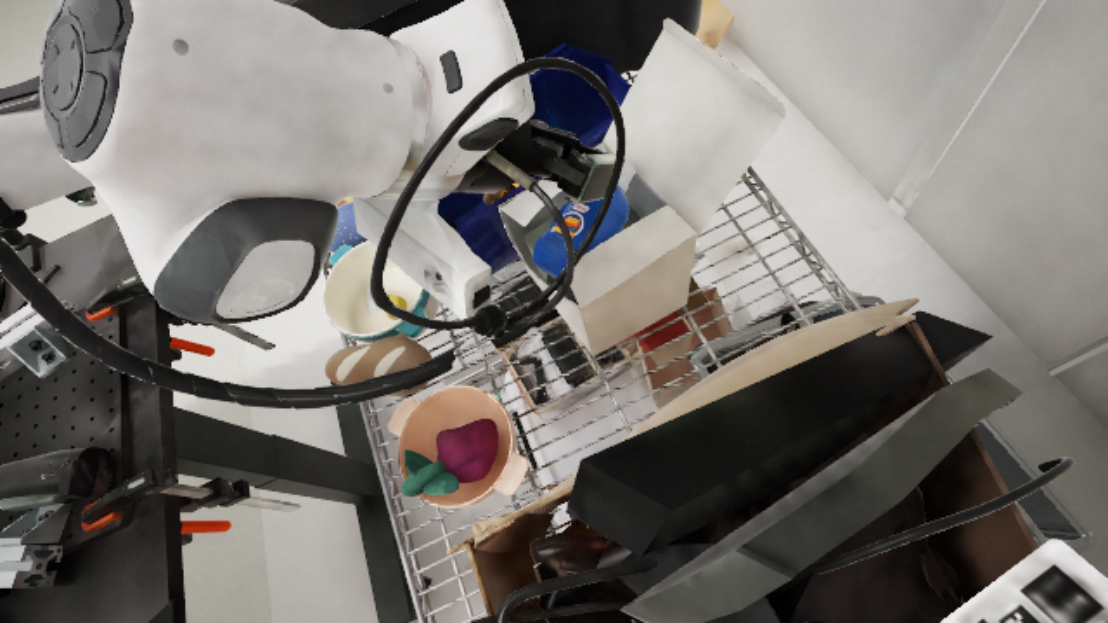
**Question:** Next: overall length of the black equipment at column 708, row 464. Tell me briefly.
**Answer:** 9.3 in, roughly.

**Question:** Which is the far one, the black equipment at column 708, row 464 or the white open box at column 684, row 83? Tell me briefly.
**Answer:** The white open box.

